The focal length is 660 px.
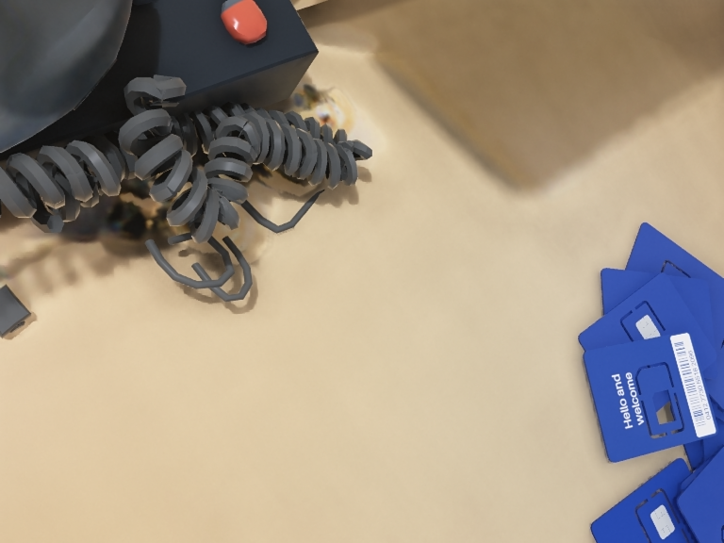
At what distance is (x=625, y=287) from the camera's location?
27.7 cm

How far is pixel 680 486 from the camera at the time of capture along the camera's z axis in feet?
0.85

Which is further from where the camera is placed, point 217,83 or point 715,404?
point 715,404

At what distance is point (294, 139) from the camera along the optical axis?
7.86 inches

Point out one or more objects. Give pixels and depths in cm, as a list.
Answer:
- coiled phone cord (177, 145): 16.5 cm

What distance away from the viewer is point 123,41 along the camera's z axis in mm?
179

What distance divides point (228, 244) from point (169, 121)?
0.156ft

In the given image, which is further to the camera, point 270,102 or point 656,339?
point 656,339

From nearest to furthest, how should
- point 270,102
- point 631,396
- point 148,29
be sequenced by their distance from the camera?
1. point 148,29
2. point 270,102
3. point 631,396

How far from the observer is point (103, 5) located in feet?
0.48

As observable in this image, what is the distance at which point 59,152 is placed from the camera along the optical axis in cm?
14.9

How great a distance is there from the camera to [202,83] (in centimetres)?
18.8

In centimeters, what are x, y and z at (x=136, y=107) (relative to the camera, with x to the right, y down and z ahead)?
(-5.8, -4.2, 17.1)

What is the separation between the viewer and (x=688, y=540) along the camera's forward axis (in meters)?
0.26

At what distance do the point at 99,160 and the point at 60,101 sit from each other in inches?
0.59

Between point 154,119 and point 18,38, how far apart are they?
3.6cm

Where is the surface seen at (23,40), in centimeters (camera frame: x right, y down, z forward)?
(-6.9, -4.7, 13.5)

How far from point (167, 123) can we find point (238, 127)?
2.5 cm
